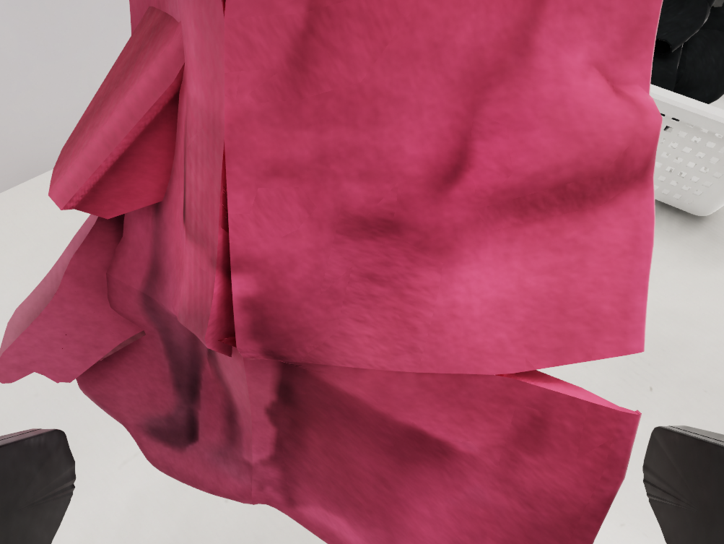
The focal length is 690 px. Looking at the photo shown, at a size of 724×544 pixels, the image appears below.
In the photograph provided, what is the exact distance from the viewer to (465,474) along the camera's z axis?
0.358ft

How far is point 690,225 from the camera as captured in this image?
1.838 ft

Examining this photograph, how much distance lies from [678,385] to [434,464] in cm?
39.9

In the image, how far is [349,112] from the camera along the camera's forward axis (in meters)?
0.089

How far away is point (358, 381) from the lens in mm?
112

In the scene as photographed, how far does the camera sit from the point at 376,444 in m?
0.119

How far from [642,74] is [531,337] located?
0.124 feet

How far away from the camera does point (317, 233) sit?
0.100m

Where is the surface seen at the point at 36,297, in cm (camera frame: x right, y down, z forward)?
(-6.8, 0.5, 14.4)

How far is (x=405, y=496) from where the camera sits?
0.394 ft

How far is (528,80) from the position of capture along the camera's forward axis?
87mm

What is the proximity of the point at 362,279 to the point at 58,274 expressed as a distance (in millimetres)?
75

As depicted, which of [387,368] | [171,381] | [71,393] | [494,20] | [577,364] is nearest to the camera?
[494,20]

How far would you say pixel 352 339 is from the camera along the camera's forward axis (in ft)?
0.355

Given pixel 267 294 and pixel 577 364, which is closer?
pixel 267 294

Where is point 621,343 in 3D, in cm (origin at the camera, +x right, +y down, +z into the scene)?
(3.5, 1.0, 9.3)

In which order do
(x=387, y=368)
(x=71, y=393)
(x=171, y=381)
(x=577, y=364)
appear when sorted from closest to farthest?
1. (x=387, y=368)
2. (x=171, y=381)
3. (x=71, y=393)
4. (x=577, y=364)

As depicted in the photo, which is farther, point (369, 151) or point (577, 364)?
point (577, 364)

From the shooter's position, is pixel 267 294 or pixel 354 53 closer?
pixel 354 53

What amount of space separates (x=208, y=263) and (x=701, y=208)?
0.538 meters

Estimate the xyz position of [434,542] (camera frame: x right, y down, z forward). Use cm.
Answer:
(1.3, 4.7, 12.0)

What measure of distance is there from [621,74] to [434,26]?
2.5 cm
